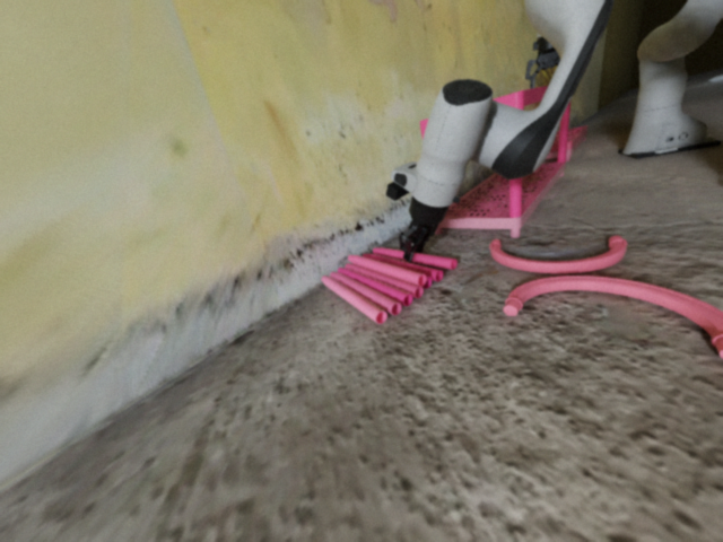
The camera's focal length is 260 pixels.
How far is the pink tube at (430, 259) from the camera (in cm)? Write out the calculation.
Real size ≈ 10.0 cm
Edges: (413, 257), (457, 264)
Size in pixels = sqrt((457 - 413)^2 + (264 - 257)^2) = 45 px
Distance = focal length * real size / size in pixels = 260 * 10.0 / 45 = 57.8 cm
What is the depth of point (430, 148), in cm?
41.2
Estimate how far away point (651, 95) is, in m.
0.89
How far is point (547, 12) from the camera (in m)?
0.39
